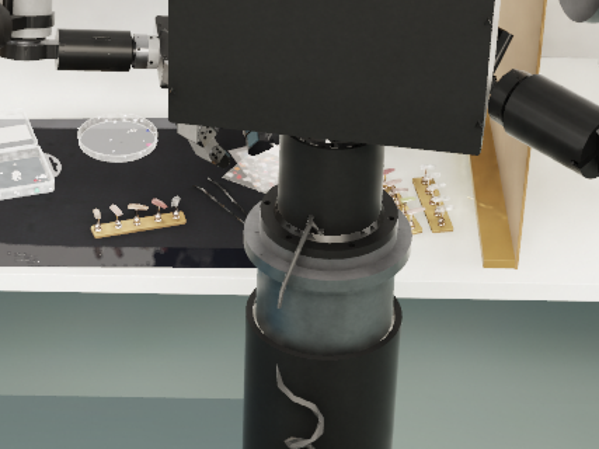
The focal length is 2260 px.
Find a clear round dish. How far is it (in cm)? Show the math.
Position in the image: (103, 129)
Opposite edges: (78, 142), (156, 132)
Size in pixels = sqrt((156 - 78)**2 + (142 - 132)**2) = 79 px
Actual size ~ 10.3 cm
Depth = focal length * actual size / size in pixels = 2260 * 10.3 / 79 = 294.7 cm
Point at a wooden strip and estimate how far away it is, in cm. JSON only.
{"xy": [98, 233], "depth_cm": 269.0}
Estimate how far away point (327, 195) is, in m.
2.131
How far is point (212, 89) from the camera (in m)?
2.049
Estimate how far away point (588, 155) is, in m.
2.305
